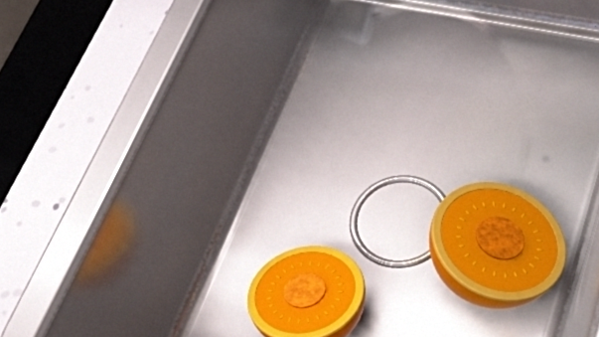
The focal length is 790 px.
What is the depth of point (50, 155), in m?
0.266
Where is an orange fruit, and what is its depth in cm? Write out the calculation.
Pixel: (487, 253)
Edge pixels: (429, 245), (566, 245)
Size in pixels = 566 − 429 = 137 px
True size ≈ 4.8 cm
Depth = focal length × true size ÷ size in pixels = 790 × 4.8 ÷ 137 = 27.7 cm
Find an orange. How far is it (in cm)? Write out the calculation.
Pixel: (286, 296)
Edge pixels: (247, 299), (365, 299)
Size in pixels = 365 − 247 = 118 px
True size ≈ 4.2 cm
Depth = focal length × true size ÷ size in pixels = 790 × 4.2 ÷ 118 = 28.1 cm
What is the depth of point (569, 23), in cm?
32.0
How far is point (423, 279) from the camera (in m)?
0.293
